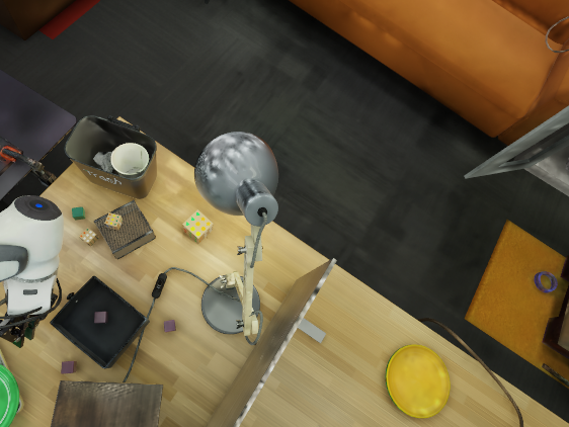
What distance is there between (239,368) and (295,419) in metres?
0.18

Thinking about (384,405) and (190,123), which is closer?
(384,405)

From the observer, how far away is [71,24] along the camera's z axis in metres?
2.03

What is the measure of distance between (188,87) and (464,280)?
1665 millimetres

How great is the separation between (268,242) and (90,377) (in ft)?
1.76

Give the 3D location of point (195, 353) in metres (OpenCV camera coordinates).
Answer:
(-0.216, 0.341, 0.986)

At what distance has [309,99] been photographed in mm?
2173

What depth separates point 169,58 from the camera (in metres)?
2.08

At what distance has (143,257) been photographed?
1033 mm

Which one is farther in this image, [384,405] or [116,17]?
[116,17]

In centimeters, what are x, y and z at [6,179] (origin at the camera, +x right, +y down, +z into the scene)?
(-68.8, -8.4, 98.6)

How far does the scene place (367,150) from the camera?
2.14 metres

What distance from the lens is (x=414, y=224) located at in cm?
205.6

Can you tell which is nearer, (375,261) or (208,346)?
(208,346)

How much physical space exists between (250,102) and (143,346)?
1.45m

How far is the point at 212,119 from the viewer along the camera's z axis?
6.612 ft

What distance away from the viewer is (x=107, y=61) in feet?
6.57
